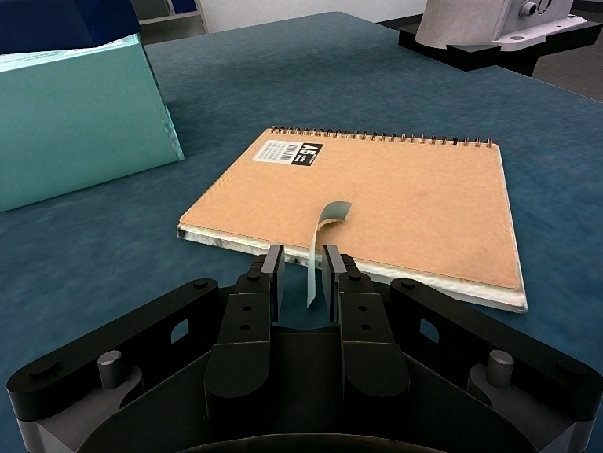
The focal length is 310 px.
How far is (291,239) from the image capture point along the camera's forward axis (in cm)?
19.4

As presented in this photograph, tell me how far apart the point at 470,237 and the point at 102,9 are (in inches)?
12.39

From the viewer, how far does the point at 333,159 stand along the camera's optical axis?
0.850 feet

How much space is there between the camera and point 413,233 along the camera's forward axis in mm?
187

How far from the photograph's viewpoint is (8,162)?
24.8 centimetres

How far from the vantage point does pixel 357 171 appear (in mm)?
242

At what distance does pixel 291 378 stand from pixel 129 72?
0.890ft

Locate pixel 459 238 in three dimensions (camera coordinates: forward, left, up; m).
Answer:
(0.180, -0.093, -0.007)

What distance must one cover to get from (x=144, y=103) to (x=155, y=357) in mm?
242

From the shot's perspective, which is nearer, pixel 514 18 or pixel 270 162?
pixel 270 162

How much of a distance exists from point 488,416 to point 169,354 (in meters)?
0.08

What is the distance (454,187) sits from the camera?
0.705 feet

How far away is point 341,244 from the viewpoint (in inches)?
7.34

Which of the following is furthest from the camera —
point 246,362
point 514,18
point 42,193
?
point 514,18

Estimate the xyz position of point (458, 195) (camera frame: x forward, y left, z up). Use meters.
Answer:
(0.208, -0.107, 0.021)

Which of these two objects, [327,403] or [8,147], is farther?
[8,147]

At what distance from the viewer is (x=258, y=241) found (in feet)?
0.65
